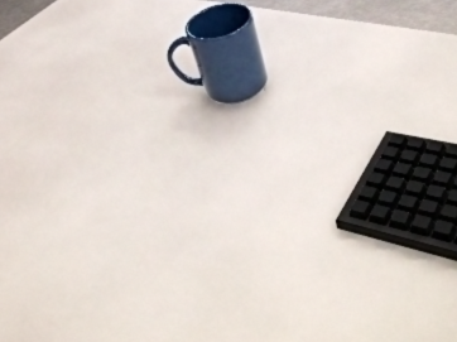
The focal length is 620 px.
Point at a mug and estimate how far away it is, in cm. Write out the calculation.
Pixel: (217, 28)
Edges: (203, 9), (226, 104)
Apparent span = sqrt((226 - 203)^2 + (104 - 9)^2) = 98 px
Physical span: about 11.7 cm
Depth = focal length * physical span / apparent span = 620 * 11.7 / 98 = 74.0 cm
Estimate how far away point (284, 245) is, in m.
0.58
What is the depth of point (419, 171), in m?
0.58
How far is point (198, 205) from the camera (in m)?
0.64
